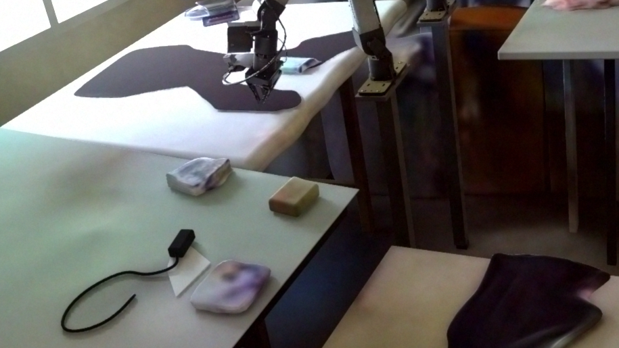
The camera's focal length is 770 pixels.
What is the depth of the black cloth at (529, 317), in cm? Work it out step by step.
Real span ~ 24.2 cm
Opposite edges: (455, 314), (599, 320)
Apparent span = sqrt((599 - 455)**2 + (320 - 314)**2) = 144 px
Distance from the camera = focal length * real span / apparent span = 770 * 24.2 / 144 = 129.4 cm
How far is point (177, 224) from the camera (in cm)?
156.7
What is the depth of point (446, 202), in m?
3.038
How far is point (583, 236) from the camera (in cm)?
267.5
